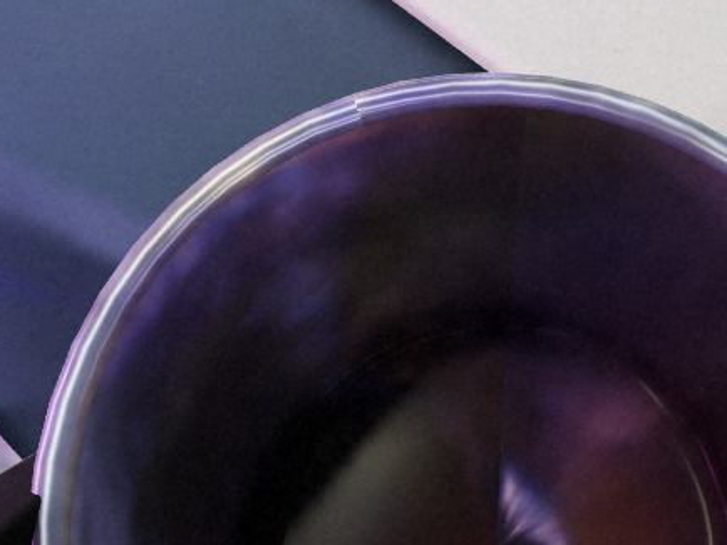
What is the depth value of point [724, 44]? It's 21.3 cm away.
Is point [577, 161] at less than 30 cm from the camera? Yes.
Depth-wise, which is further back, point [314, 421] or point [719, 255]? My answer is point [314, 421].
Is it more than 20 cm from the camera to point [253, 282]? No.
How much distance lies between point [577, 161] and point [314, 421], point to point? About 6.1 cm, straight-line.
